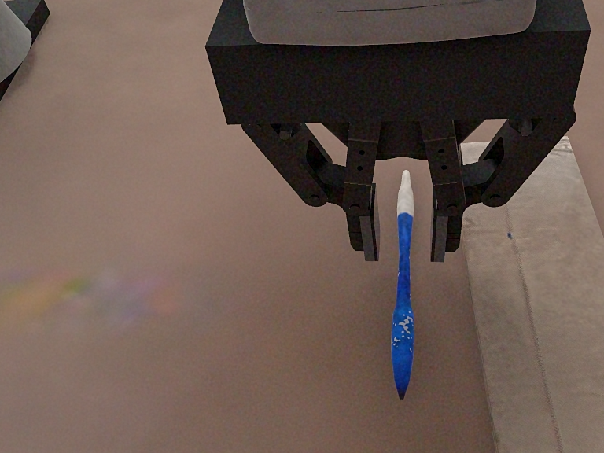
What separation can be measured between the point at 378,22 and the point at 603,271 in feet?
0.77

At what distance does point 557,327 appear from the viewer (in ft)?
0.98

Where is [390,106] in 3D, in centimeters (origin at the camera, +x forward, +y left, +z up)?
(16.4, -2.3, 3.1)

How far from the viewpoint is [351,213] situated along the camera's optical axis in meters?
0.29

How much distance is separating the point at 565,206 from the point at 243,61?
247 millimetres

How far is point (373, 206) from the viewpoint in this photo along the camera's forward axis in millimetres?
301

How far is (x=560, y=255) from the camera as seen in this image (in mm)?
325

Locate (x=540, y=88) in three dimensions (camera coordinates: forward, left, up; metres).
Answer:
(0.154, -0.058, 0.034)

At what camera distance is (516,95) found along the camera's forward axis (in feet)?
0.51

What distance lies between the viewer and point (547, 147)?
0.25 meters

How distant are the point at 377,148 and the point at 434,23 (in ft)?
0.40

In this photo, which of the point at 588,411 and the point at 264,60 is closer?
the point at 264,60

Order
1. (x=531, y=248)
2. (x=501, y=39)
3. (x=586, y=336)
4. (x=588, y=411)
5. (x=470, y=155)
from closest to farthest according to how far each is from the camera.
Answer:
1. (x=501, y=39)
2. (x=588, y=411)
3. (x=586, y=336)
4. (x=531, y=248)
5. (x=470, y=155)

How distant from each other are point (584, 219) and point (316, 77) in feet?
0.77

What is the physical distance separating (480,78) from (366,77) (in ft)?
0.09

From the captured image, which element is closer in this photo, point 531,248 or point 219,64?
point 219,64

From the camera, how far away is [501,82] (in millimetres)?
154

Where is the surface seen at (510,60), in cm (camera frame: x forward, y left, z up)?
(14.9, -4.9, 3.9)

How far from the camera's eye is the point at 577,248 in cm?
32.7

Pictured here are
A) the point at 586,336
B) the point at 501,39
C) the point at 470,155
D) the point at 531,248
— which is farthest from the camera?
the point at 470,155

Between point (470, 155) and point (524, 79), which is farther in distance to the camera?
point (470, 155)

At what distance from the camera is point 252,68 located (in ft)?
0.53

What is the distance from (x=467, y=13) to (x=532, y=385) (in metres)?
0.20
